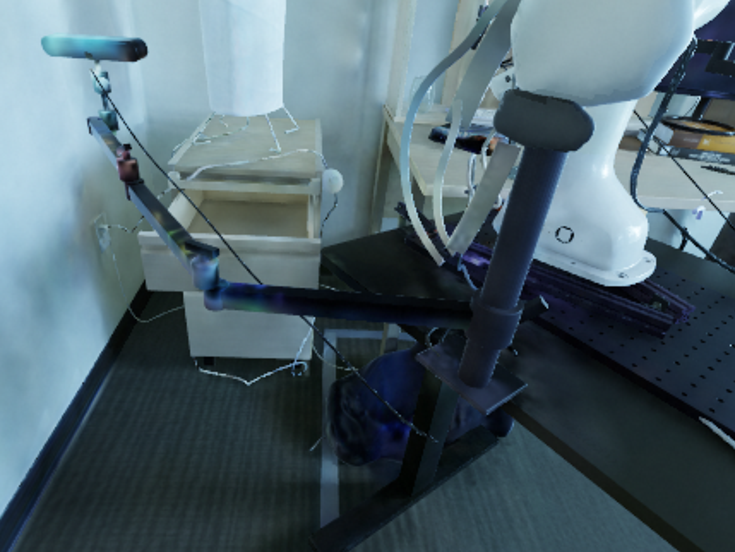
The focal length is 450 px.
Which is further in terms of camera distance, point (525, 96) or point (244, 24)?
point (244, 24)

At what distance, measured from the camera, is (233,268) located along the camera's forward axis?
97.9 centimetres

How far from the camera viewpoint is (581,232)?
628 mm

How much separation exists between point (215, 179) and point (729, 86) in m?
1.439

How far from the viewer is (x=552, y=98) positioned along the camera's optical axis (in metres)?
0.340

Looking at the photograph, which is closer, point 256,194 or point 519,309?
point 519,309

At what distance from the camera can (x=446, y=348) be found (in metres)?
0.538

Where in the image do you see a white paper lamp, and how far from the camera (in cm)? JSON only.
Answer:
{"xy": [244, 86], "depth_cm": 113.1}

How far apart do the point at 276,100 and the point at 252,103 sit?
3.97 inches

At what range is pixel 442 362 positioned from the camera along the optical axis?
0.517 m

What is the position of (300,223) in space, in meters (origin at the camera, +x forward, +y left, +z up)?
(1.313, 0.204, 0.154)

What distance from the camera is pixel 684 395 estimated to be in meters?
0.520

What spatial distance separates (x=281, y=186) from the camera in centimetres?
115.0

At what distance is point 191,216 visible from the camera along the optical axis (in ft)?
4.084

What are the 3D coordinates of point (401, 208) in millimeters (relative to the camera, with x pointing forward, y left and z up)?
(815, -56, 121)

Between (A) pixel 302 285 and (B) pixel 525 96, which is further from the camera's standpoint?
(A) pixel 302 285

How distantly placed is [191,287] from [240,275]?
0.120 m

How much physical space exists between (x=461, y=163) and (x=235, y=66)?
2.046ft
